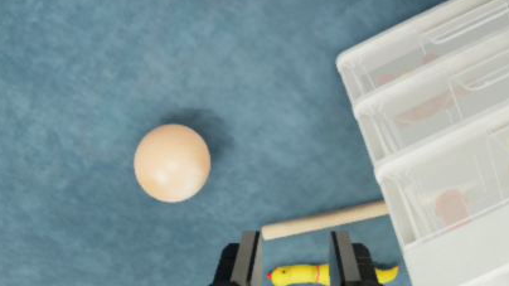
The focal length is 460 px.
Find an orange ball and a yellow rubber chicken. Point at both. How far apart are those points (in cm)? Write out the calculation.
Orange ball: pixel (166, 164), depth ≈ 33.3 cm
Yellow rubber chicken: pixel (309, 274), depth ≈ 51.8 cm
Offset across the image ≈ 16.7 cm
Depth offset = 51.8 - 33.3 = 18.5 cm
Straight-line distance = sqrt(offset across the image^2 + depth offset^2) = sqrt(16.7^2 + 18.5^2) = 24.9 cm
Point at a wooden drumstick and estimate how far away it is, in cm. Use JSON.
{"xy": [315, 224], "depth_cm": 46.5}
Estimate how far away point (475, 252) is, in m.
0.19
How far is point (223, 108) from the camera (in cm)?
37.4
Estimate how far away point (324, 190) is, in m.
0.45
